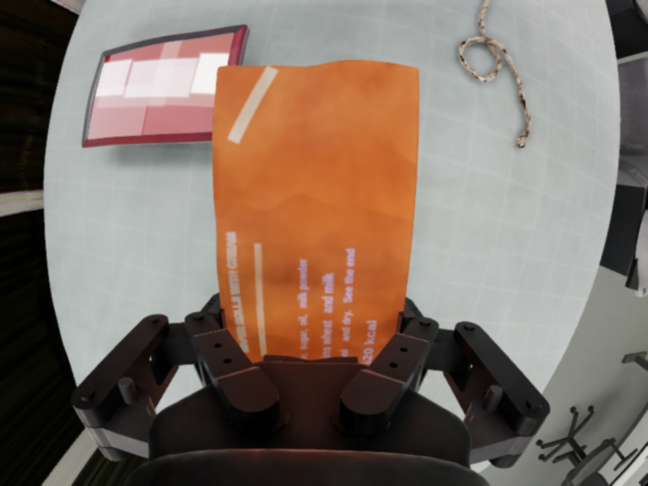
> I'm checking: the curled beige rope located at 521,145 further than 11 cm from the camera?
yes
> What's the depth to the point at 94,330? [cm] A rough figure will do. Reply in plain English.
Around 26 cm.
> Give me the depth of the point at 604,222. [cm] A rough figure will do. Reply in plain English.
Approximately 23 cm.
